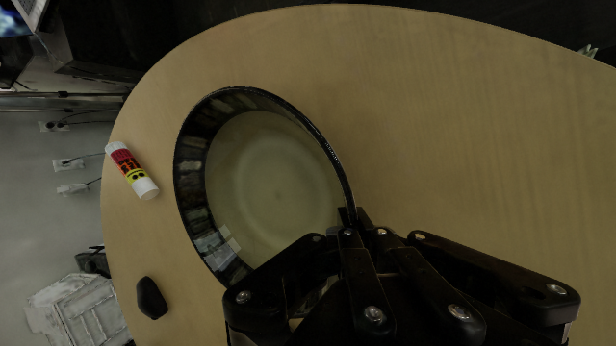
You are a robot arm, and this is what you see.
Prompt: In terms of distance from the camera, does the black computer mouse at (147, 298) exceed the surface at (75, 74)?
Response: no

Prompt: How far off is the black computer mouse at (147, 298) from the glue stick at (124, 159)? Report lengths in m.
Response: approximately 0.296 meters

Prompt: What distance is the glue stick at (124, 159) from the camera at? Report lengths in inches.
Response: approximately 14.4 inches

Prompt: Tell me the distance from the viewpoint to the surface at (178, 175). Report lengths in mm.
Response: approximately 224 millimeters

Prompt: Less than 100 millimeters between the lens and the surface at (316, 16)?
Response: no

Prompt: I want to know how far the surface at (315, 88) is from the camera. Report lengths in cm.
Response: approximately 21.1 centimeters

